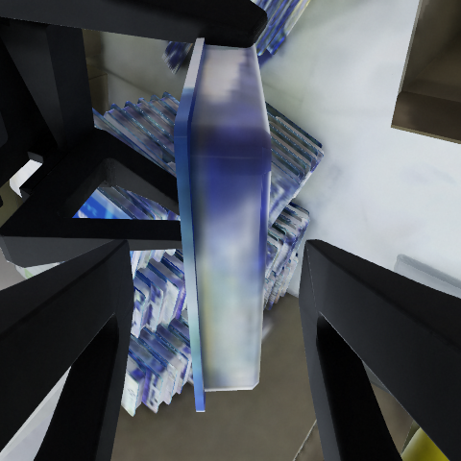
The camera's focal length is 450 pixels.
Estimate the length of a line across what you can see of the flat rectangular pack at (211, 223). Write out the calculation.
Physical size ≈ 1.4 cm
Opposite edges: (180, 226), (267, 220)
Apparent size = √((267 - 180)² + (226 - 220)²) = 87 px
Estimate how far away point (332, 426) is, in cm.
6.5
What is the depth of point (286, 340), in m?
0.547
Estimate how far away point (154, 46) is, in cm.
54.0
